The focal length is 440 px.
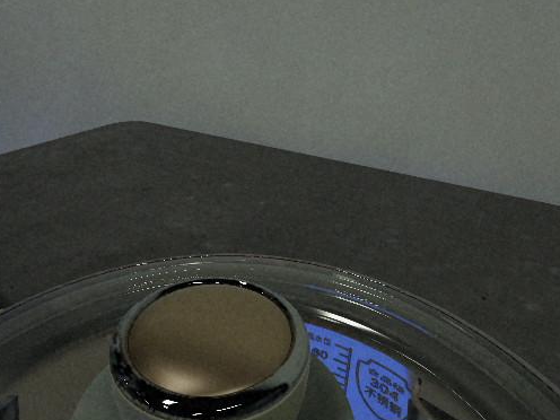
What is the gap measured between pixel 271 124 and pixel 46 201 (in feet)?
1.350

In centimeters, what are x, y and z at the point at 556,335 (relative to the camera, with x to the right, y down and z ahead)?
(23.0, 10.5, 39.9)

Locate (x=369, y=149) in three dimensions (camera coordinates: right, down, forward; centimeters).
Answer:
(14.6, -10.1, 74.8)

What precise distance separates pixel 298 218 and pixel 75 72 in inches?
31.38

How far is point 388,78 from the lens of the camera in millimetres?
689

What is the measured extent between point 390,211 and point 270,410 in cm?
53.9

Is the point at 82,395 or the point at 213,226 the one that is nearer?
the point at 82,395

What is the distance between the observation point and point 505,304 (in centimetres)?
43.4

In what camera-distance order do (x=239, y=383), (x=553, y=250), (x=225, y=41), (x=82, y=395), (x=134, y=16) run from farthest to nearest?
(x=134, y=16) > (x=225, y=41) > (x=553, y=250) > (x=82, y=395) > (x=239, y=383)

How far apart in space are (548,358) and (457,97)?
0.396 metres

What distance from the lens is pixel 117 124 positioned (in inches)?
37.65

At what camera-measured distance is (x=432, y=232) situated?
55.7 centimetres

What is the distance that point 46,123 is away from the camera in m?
1.194

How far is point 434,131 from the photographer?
0.686 meters

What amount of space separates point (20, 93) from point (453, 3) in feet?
3.753

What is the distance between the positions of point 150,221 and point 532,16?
1.784 ft

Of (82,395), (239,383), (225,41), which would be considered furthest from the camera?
(225,41)

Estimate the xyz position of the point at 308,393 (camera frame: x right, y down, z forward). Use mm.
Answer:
(7, 47, 118)

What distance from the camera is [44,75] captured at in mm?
1121

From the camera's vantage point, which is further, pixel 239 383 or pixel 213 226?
pixel 213 226

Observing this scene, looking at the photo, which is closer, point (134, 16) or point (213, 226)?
point (213, 226)

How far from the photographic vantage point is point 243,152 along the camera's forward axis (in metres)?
0.804

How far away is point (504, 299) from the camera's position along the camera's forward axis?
441mm
